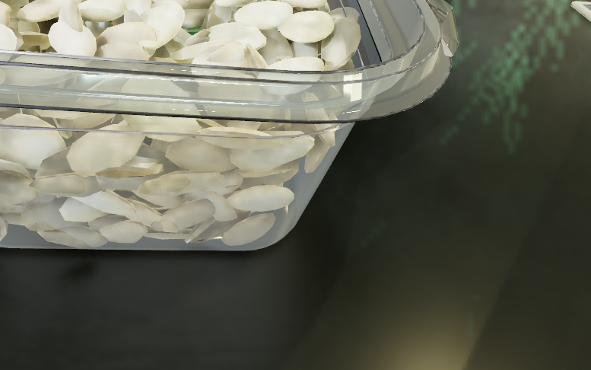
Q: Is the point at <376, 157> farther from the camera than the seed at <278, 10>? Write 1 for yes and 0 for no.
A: 1
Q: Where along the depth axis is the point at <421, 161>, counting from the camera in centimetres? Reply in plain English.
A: Somewhere near 16.0 cm.
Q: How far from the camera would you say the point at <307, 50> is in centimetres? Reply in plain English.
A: Estimated at 11.3 cm.
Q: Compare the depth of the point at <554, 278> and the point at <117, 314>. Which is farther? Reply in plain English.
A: The point at <554, 278> is the more distant one.
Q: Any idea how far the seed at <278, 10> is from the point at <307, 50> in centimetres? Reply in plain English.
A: That's roughly 1.3 cm.
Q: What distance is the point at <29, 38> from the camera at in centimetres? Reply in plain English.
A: Close to 10.1 cm.
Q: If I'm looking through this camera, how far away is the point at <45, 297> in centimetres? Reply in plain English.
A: Estimated at 10.6 cm.
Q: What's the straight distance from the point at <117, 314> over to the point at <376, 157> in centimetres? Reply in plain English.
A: I get 10.0 cm.
